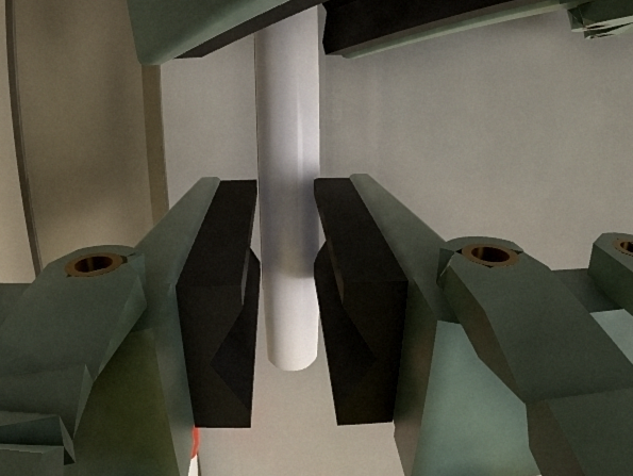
With the spot at pixel [350, 22] set to zero depth, the spot at pixel [472, 179] sits at 2.7 centimetres.
The spot at pixel [582, 466] lies at a distance from the spot at pixel [350, 22] of about 9.8 centimetres.
The depth of the spot at pixel [582, 466] is 2.1 centimetres.
Between the spot at pixel [360, 232] and the spot at pixel [537, 226], the distance is 7.7 centimetres.
Depth-wise, the spot at pixel [537, 226] exceeds the spot at pixel [360, 232] by 5.5 centimetres.
The estimated depth of the spot at pixel [500, 166] from the camera is 12.4 centimetres.
The actual distance between the spot at pixel [134, 304] and the spot at pixel [472, 179] is close to 10.5 centimetres.
The distance between the lens and the spot at pixel [134, 304] is 4.2 centimetres.
